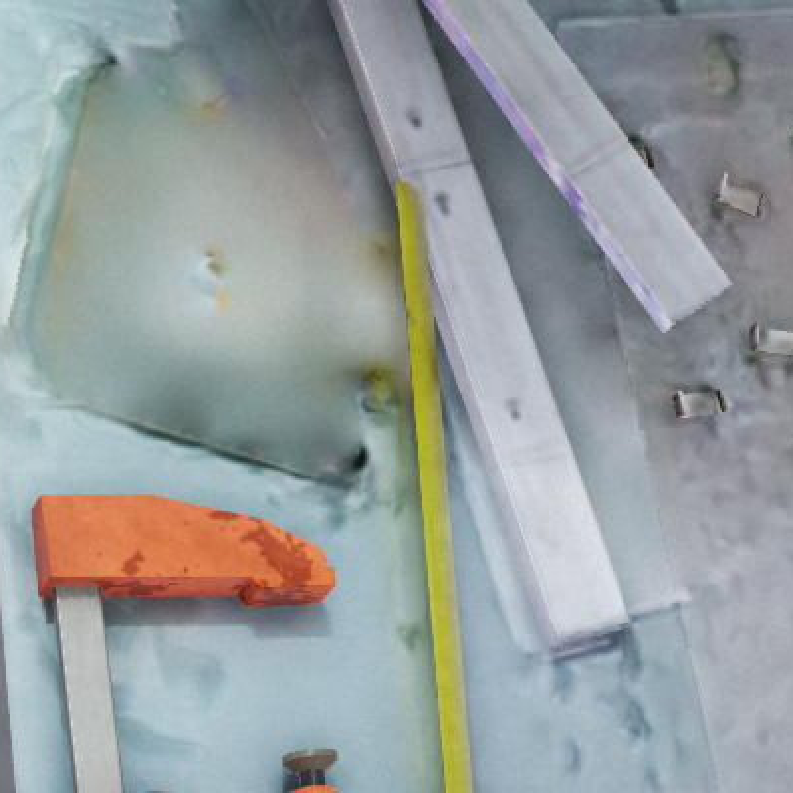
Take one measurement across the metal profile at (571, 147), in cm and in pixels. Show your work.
True size: about 2.7 cm
Edge pixels: (543, 168), (612, 118)
Apparent size = sqrt((612 - 543)^2 + (168 - 118)^2) = 85 px
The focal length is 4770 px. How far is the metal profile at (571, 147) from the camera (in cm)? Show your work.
Depth = focal length * true size / apparent size = 4770 * 2.7 / 85 = 151.5 cm
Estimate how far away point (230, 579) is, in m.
1.419
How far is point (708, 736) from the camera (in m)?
1.477
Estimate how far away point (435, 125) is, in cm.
150.3
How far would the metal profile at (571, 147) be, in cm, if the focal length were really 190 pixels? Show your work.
Depth = focal length * true size / apparent size = 190 * 2.7 / 85 = 6.0 cm
